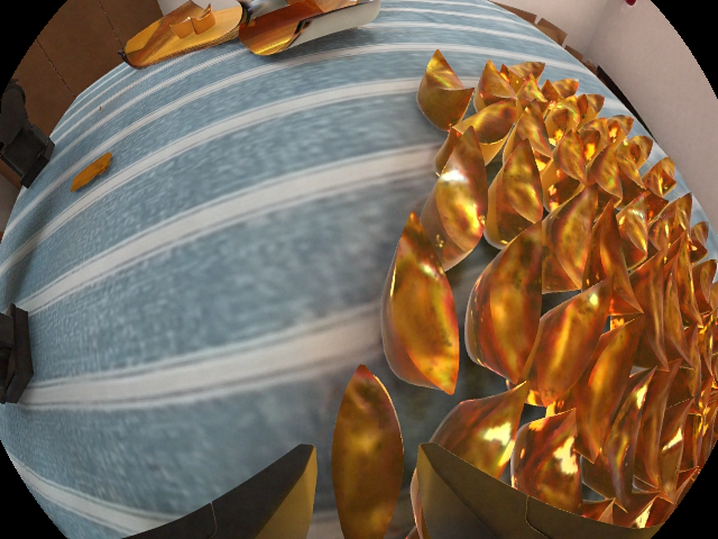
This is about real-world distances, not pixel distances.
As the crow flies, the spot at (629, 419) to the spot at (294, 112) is 243 mm.
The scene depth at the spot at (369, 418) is 65 mm.
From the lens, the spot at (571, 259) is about 84 mm away.
